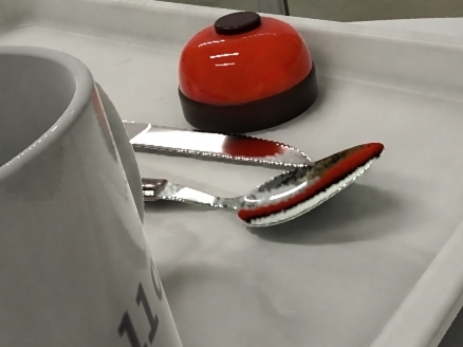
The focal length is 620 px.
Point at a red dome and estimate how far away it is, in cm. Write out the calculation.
Location: (257, 53)
Opposite edges: (178, 85), (311, 58)
Apparent size = sqrt((311 - 178)^2 + (85 - 58)^2) = 136 px
Real size ≈ 6.5 cm
Depth = focal length * real size / apparent size = 620 * 6.5 / 136 = 29.6 cm
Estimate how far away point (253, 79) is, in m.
0.280
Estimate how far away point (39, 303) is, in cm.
9.5
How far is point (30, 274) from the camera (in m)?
0.093
